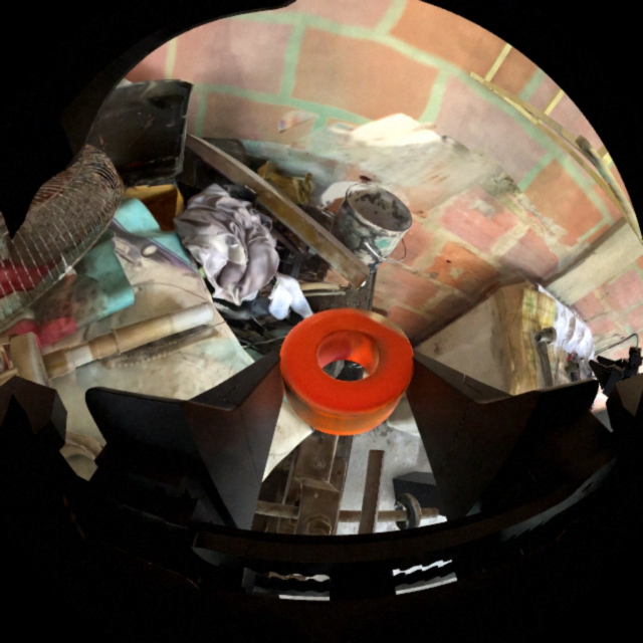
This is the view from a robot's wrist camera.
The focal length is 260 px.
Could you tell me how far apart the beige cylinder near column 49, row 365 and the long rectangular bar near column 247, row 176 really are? 475 millimeters.
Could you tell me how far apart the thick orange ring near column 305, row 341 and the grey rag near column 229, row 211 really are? 384 millimeters.
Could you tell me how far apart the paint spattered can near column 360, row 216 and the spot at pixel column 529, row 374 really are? 625 millimeters.
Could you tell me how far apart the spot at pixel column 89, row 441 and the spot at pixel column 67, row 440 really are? 20 millimeters.
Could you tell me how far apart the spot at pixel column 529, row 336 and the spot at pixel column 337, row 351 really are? 799 millimeters.
